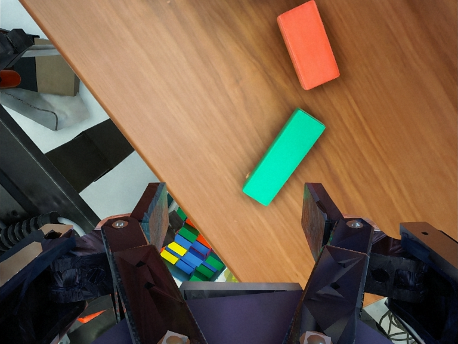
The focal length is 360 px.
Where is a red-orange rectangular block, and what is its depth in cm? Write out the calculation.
Position in the image: (309, 52)
Edge pixels: (294, 7), (322, 83)
Size in pixels = √((322 − 294)² + (83 − 7)²) = 81 px
Physical size ≈ 6.0 cm
Distance from the camera = focal length × physical size ÷ size in pixels = 360 × 6.0 ÷ 81 = 26.7 cm
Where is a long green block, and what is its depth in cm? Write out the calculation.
Position in the image: (300, 122)
Edge pixels: (254, 198), (312, 115)
Size in pixels = √((312 − 254)² + (198 − 115)²) = 101 px
Physical size ≈ 9.1 cm
Distance from the camera = focal length × physical size ÷ size in pixels = 360 × 9.1 ÷ 101 = 32.4 cm
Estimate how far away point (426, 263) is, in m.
0.105
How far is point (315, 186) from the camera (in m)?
0.149
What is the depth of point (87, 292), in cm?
11.1
